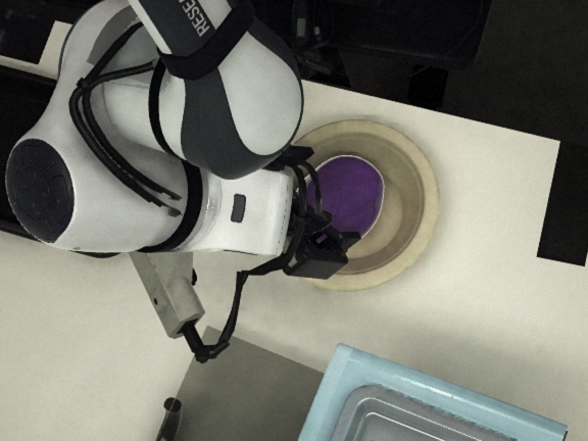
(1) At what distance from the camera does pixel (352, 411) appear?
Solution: 36.2 inches
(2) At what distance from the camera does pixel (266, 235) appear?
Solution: 37.0 inches
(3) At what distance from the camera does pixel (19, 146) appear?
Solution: 34.1 inches
